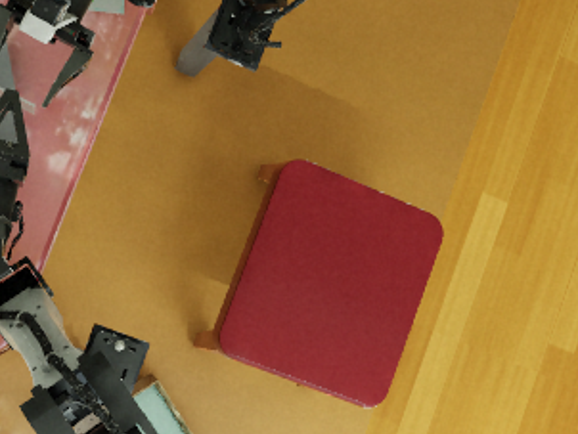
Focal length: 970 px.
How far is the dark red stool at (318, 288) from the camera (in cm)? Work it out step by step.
Real span: about 36.1 cm
Edge pixels: (285, 380), (359, 181)
Apparent span = sqrt((359 - 285)^2 + (380 - 181)^2) = 212 px
Depth = focal length * real span / apparent span = 970 * 36.1 / 212 = 165.2 cm
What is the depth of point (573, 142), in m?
2.12
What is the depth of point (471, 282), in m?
2.06
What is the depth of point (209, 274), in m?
1.92
